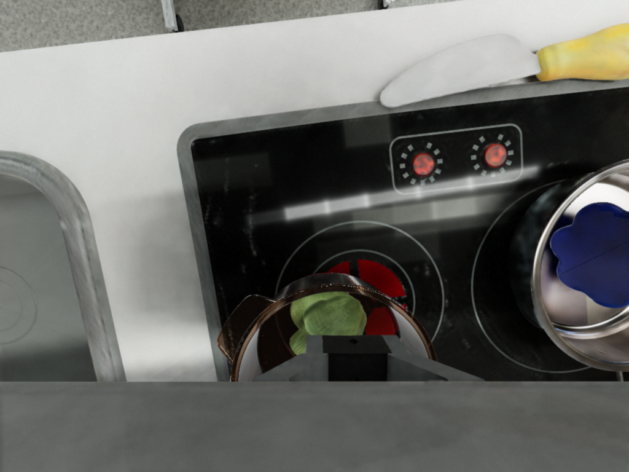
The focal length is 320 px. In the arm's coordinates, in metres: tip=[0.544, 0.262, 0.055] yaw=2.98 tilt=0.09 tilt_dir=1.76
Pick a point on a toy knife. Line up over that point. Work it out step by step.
Toy knife: pixel (455, 64)
Spot straight below the gripper: (340, 320)
Error right in the image ≈ 0.059 m
Error up in the image ≈ 0.116 m
Image right, in the arm's axes = (cos(yaw), sin(yaw)) = (cos(2.98), sin(2.98)) = (-0.987, 0.161)
Image up, in the arm's axes = (-sin(yaw), cos(yaw)) = (-0.161, -0.987)
Move = error right × image right + error up × image up = 0.059 × (-0.987, 0.161) + 0.116 × (-0.161, -0.987) = (-0.077, -0.105) m
Target = tip + move = (0.544, 0.262) + (-0.077, -0.105) = (0.467, 0.157) m
Length of the move = √((-0.077)² + (-0.105)²) = 0.130 m
Lined up already (within 0.02 m)? 0.130 ≥ 0.02, so no
